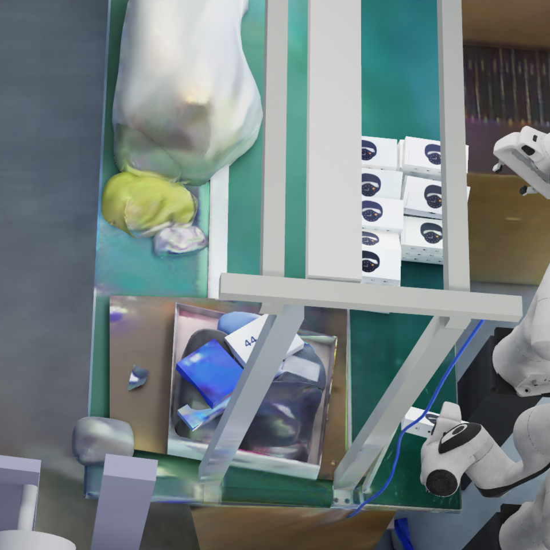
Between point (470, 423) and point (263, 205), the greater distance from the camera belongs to point (470, 423).
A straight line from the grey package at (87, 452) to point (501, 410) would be one hundred ten centimetres long.
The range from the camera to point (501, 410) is four hundred sixty-nine centimetres.
